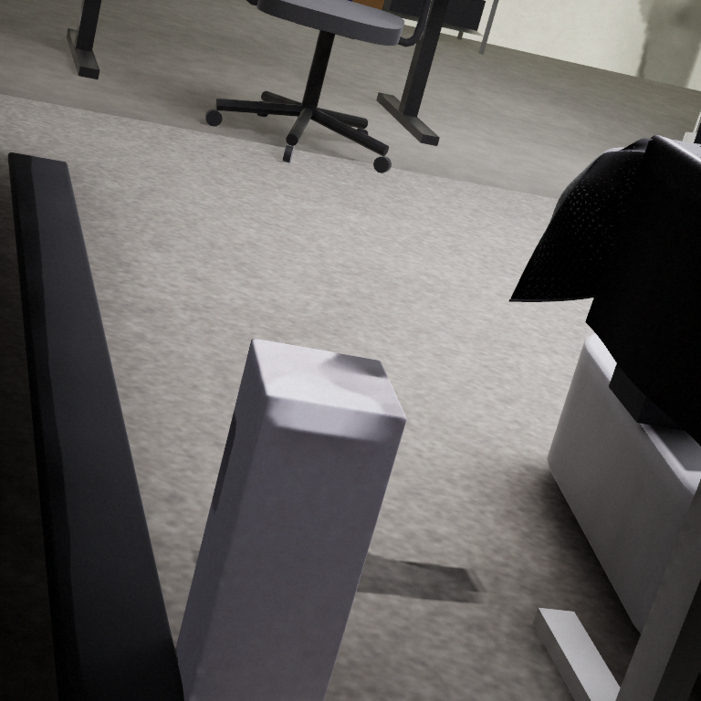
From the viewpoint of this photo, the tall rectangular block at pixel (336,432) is 161 centimetres away.
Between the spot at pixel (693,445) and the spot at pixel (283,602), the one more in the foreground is the spot at pixel (283,602).
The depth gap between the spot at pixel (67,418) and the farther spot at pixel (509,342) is 103 centimetres.
